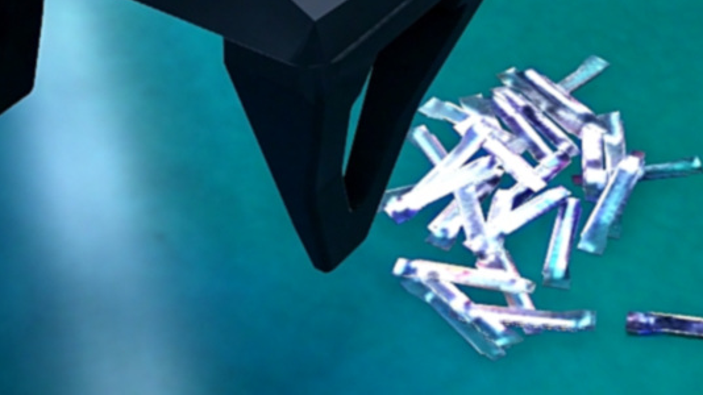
### What's the depth to the small strip at pixel (442, 308)?
[A] 0.461 m [B] 1.285 m [C] 0.770 m
[A] 0.461 m

### distance camera the spot at pixel (170, 353)
[A] 0.847 m [B] 0.242 m [C] 0.453 m
[C] 0.453 m

### What depth does the camera see the spot at pixel (184, 34) at?
[A] 0.384 m [B] 0.829 m [C] 0.564 m [D] 1.219 m
[C] 0.564 m

### Estimate how far from the lens the spot at pixel (299, 156) is.
[A] 0.315 m [B] 0.173 m [C] 0.573 m
[A] 0.315 m

### What's the z-distance of the spot at pixel (249, 61) from the camera?
[A] 0.295 m [B] 1.222 m [C] 0.600 m [D] 2.489 m
[A] 0.295 m

